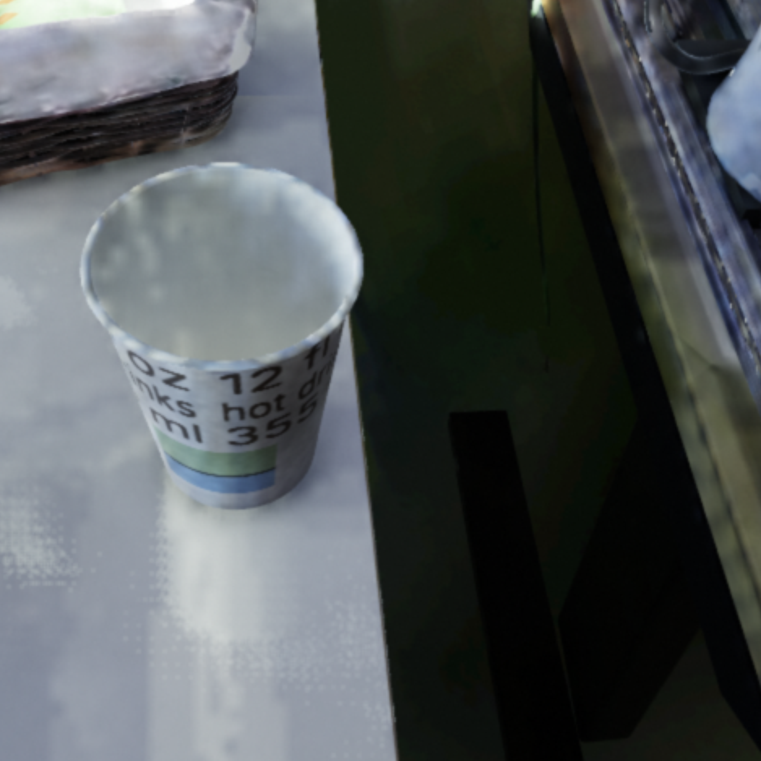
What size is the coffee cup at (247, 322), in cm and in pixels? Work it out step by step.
True span ≈ 12.2 cm
Edge pixels: (175, 169), (312, 460)
Apparent span = √((312 - 175)² + (460 - 169)²) = 322 px
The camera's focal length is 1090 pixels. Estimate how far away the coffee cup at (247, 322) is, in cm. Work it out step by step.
Distance = focal length · true span / apparent span = 1090 · 12.2 / 322 = 41.3 cm
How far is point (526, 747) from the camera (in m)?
1.098
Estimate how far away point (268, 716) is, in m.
0.375
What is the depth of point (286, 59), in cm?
59.1
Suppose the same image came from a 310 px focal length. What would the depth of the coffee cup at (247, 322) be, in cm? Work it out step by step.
Distance = focal length · true span / apparent span = 310 · 12.2 / 322 = 11.7 cm
